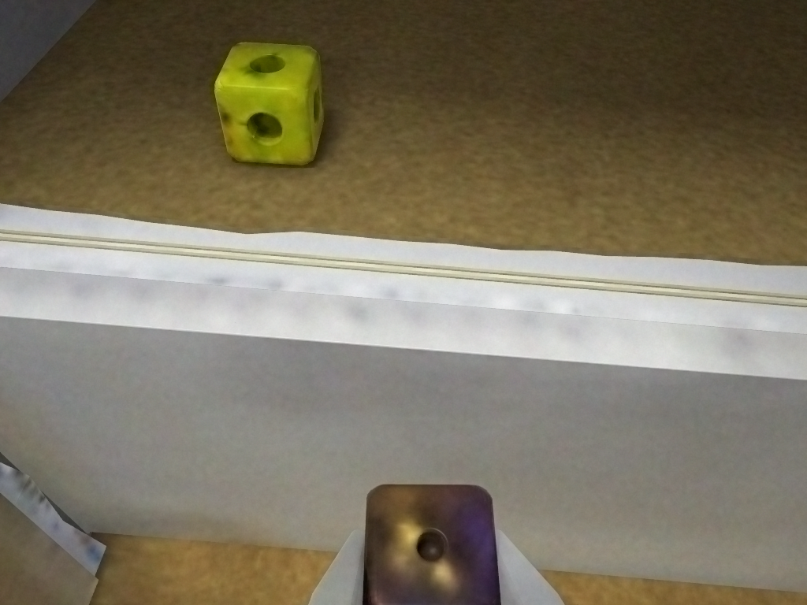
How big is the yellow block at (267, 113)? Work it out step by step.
Real size ≈ 4.9 cm
Edge pixels: (265, 163), (272, 43)
Apparent size = √((272 - 265)² + (163 - 43)²) = 120 px
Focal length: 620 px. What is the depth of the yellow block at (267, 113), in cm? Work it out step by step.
Depth = focal length × real size / apparent size = 620 × 4.9 / 120 = 25.3 cm
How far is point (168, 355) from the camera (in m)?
0.22
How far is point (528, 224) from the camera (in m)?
0.24
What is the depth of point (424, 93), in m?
0.30
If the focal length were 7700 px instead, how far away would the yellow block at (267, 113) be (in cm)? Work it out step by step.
Depth = focal length × real size / apparent size = 7700 × 4.9 / 120 = 314.4 cm
